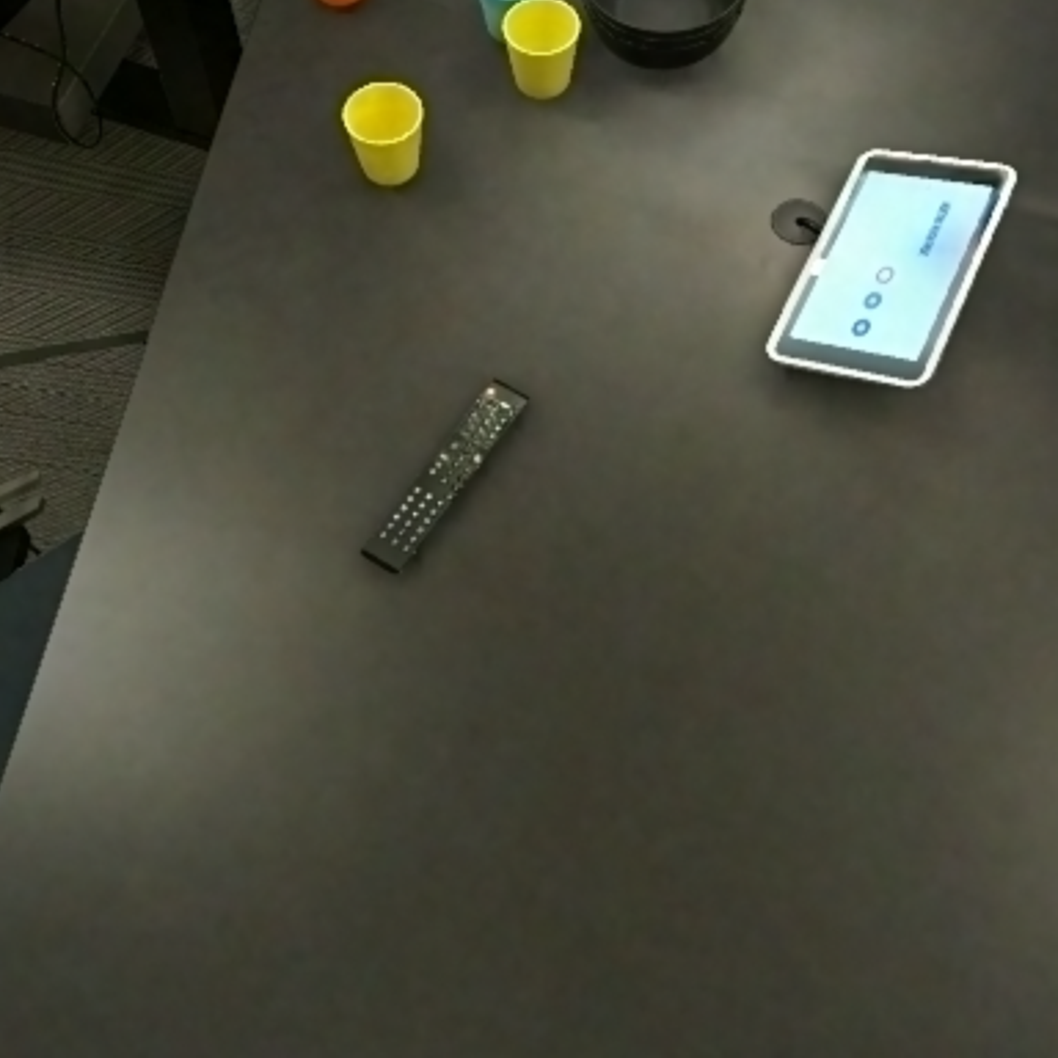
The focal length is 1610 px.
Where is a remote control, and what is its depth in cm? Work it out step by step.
Pixel: (428, 511)
Opposite edges: (377, 564), (512, 386)
Span in pixels = √((512 - 377)² + (564 - 386)²) = 223 px
Real span ≈ 21.0 cm
Depth = focal length × real span / span in pixels = 1610 × 21.0 / 223 = 151.6 cm
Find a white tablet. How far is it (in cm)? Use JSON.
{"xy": [894, 293], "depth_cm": 147.4}
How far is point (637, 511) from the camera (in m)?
1.437
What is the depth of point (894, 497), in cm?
144.0
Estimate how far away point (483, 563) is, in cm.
141.4
